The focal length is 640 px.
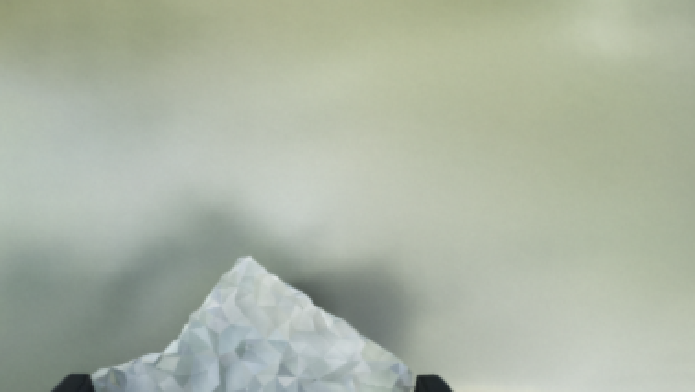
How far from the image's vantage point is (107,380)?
9.0 cm

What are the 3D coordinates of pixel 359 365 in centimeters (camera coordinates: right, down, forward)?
(0.2, 2.5, 9.3)

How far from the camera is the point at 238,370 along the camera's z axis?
9.0 centimetres

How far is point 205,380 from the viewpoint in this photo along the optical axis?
88mm

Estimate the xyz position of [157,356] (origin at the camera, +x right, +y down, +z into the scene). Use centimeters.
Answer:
(-2.8, 2.4, 9.0)

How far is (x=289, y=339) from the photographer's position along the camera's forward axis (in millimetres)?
92

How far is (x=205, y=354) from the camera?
90 millimetres

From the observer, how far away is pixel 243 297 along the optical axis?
0.090 metres

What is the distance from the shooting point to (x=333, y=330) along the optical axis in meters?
0.095

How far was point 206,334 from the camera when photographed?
0.090 metres

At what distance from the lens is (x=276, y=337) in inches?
3.60
